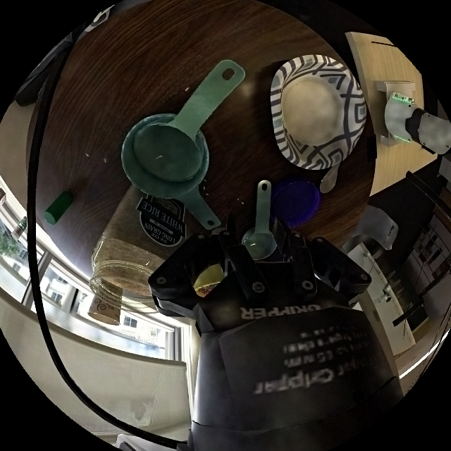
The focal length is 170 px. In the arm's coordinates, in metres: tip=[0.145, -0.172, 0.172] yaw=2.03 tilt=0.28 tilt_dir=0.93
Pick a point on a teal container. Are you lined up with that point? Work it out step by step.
Teal container: at (182, 190)
Spot straight below the gripper: (239, 181)
Error right in the image ~ -0.074 m
Error up in the image ~ 0.014 m (as if seen from straight overhead; perspective puts the point's pixel below the landing spot)
Image right, in the arm's axes = (cos(yaw), sin(yaw)) = (cos(2.03), sin(2.03)) = (-0.443, 0.896)
Image up, in the arm's axes = (-sin(yaw), cos(yaw)) = (-0.896, -0.443)
Move = error right * image right + error up * image up = -0.074 * (-0.443, 0.896) + 0.014 * (-0.896, -0.443) = (0.020, -0.073) m
Goal = tip + move = (0.145, -0.172) + (0.020, -0.073) = (0.165, -0.245) m
Length of the move = sqrt(0.020**2 + (-0.073)**2) = 0.076 m
Lined up (within 0.02 m)? 0.076 >= 0.02, so no
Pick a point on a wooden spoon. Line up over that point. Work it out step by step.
Wooden spoon: at (330, 174)
Spot straight below the gripper: (239, 181)
Error right in the image ~ 0.156 m
Error up in the image ~ 0.021 m
Image right, in the arm's axes = (cos(yaw), sin(yaw)) = (cos(2.03), sin(2.03)) = (-0.443, 0.896)
Image up, in the arm's axes = (-sin(yaw), cos(yaw)) = (-0.896, -0.443)
Move = error right * image right + error up * image up = 0.156 * (-0.443, 0.896) + 0.021 * (-0.896, -0.443) = (-0.088, 0.130) m
Goal = tip + move = (0.145, -0.172) + (-0.088, 0.130) = (0.057, -0.042) m
Length of the move = sqrt((-0.088)**2 + 0.130**2) = 0.157 m
Lined up already (within 0.02 m)? 0.157 >= 0.02, so no
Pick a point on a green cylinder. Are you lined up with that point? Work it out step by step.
Green cylinder: at (58, 211)
Spot straight below the gripper: (239, 181)
Error right in the image ~ -0.290 m
Error up in the image ~ 0.002 m
Image right, in the arm's axes = (cos(yaw), sin(yaw)) = (cos(2.03), sin(2.03)) = (-0.443, 0.896)
Image up, in the arm's axes = (-sin(yaw), cos(yaw)) = (-0.896, -0.443)
Move = error right * image right + error up * image up = -0.290 * (-0.443, 0.896) + 0.002 * (-0.896, -0.443) = (0.127, -0.261) m
Goal = tip + move = (0.145, -0.172) + (0.127, -0.261) = (0.272, -0.433) m
Length of the move = sqrt(0.127**2 + (-0.261)**2) = 0.290 m
Lined up (within 0.02 m)? 0.290 >= 0.02, so no
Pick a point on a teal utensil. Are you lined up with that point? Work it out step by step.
Teal utensil: at (256, 242)
Spot straight below the gripper: (239, 181)
Error right in the image ~ 0.041 m
Error up in the image ~ -0.124 m
Image right, in the arm's axes = (cos(yaw), sin(yaw)) = (cos(2.03), sin(2.03)) = (-0.443, 0.896)
Image up, in the arm's axes = (-sin(yaw), cos(yaw)) = (-0.896, -0.443)
Move = error right * image right + error up * image up = 0.041 * (-0.443, 0.896) + (-0.124) * (-0.896, -0.443) = (0.093, 0.092) m
Goal = tip + move = (0.145, -0.172) + (0.093, 0.092) = (0.238, -0.080) m
Length of the move = sqrt(0.093**2 + 0.092**2) = 0.131 m
Lined up (within 0.02 m)? 0.131 >= 0.02, so no
